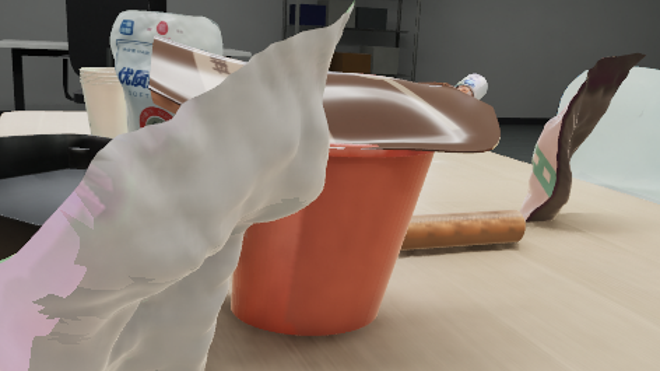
Prompt: Who's closer to the camera, the brown wooden rolling pin at pixel (509,227) or pixel (66,350)?
Response: Pixel (66,350) is nearer the lens.

Prompt: What's the camera's distance to pixel (237,347)?
Response: About 37.7 cm.

Prompt: how about pixel (200,186), is it farther than 9.5 cm from the camera
Response: Yes.

Prompt: Tell me if pixel (185,143) is beyond 13 cm from the camera.
Response: Yes.

Prompt: I'm wondering how far the brown wooden rolling pin at pixel (509,227) is from pixel (200,186).
Response: roughly 42.4 cm

Prompt: For this image, is the camera closer to pixel (403,328) or not, when compared with pixel (11,300)?
Response: No.

Prompt: Depth of pixel (315,342) from the viewer?
Response: The camera is 38.9 cm from pixel (315,342).

